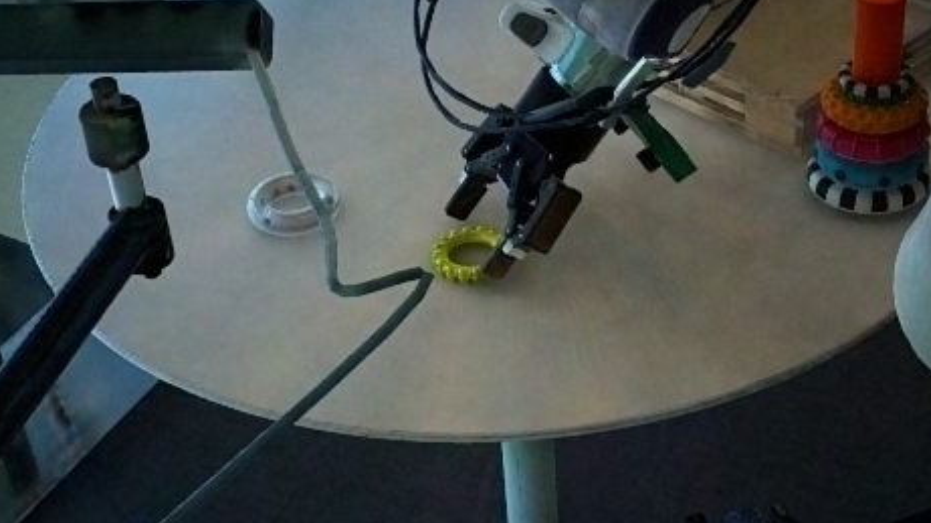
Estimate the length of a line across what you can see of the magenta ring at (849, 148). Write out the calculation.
Physical size ~ 8.9 cm
Edge pixels: (818, 135), (926, 137)
Apparent size = sqrt((926 - 818)**2 + (137 - 135)**2) = 108 px
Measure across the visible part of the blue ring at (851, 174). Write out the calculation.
Physical size ~ 9.0 cm
Edge pixels: (817, 164), (926, 164)
Apparent size = 926 - 817 = 109 px
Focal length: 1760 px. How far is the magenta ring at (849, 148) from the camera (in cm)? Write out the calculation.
Depth = focal length * physical size / apparent size = 1760 * 8.9 / 108 = 145.0 cm
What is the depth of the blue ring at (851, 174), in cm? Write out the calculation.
Depth = focal length * physical size / apparent size = 1760 * 9.0 / 109 = 145.3 cm
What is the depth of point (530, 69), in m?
1.74
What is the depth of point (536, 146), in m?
1.44
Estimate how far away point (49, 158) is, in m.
1.67
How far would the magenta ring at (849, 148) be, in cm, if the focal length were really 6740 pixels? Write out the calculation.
Depth = focal length * physical size / apparent size = 6740 * 8.9 / 108 = 555.4 cm
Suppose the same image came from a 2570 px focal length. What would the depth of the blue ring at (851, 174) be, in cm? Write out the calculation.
Depth = focal length * physical size / apparent size = 2570 * 9.0 / 109 = 212.2 cm
